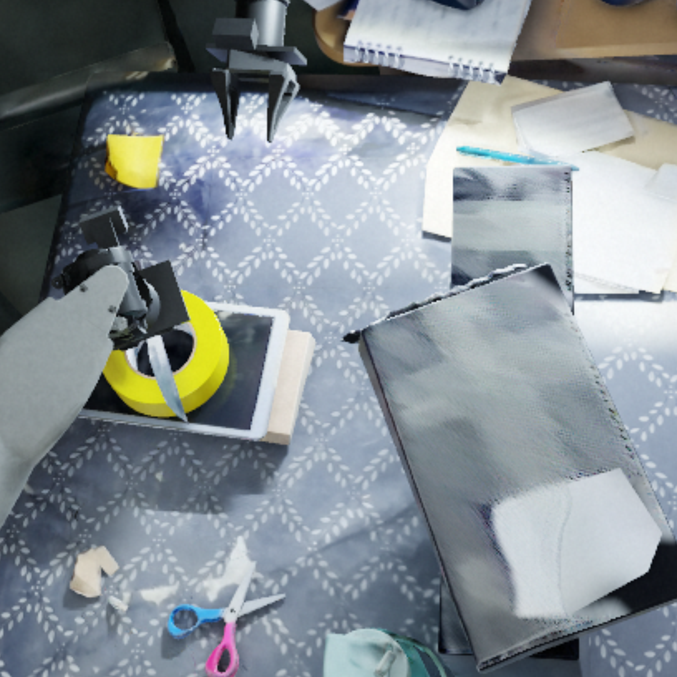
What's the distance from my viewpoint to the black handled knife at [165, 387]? 1.22 m
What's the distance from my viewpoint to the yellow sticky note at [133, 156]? 1.47 m
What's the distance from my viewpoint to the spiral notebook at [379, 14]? 1.42 m
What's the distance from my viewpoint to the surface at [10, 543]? 1.30 m
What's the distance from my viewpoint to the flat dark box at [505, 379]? 0.93 m
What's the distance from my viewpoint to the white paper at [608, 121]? 1.39 m
